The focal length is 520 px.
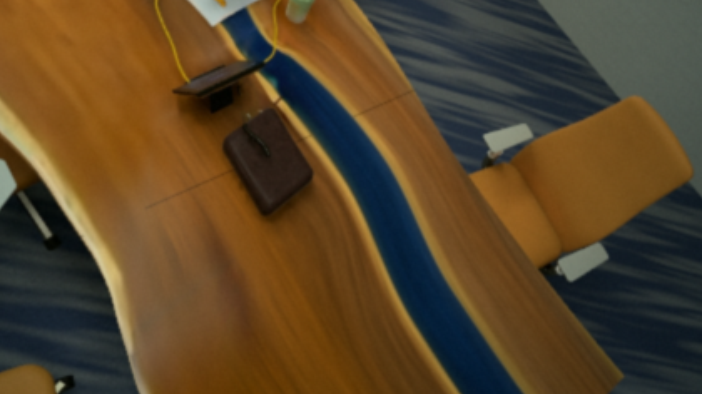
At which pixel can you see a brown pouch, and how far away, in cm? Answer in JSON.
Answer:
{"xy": [279, 156], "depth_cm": 158.3}

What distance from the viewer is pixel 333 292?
1.55m

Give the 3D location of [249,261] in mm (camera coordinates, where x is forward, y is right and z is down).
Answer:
(1503, -291, 184)

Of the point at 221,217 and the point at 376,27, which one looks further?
the point at 376,27

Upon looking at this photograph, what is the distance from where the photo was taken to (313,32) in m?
1.91

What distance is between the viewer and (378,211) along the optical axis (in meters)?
1.71

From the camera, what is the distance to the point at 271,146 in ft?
5.20

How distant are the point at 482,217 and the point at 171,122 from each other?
3.558 feet

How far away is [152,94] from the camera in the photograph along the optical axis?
159.9 cm

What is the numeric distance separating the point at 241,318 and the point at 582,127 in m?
1.50

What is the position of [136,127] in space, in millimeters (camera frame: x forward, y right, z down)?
(1539, -646, -209)

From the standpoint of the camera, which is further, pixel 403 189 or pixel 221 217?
pixel 403 189

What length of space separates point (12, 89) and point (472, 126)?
2232mm

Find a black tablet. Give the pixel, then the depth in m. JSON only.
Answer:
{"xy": [216, 85], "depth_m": 1.481}

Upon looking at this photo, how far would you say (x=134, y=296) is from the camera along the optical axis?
136.2cm

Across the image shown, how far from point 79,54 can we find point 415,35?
201.5cm

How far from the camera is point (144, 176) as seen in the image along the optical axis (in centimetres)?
149.2

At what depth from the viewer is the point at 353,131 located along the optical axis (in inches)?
70.92

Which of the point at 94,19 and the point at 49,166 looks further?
the point at 94,19
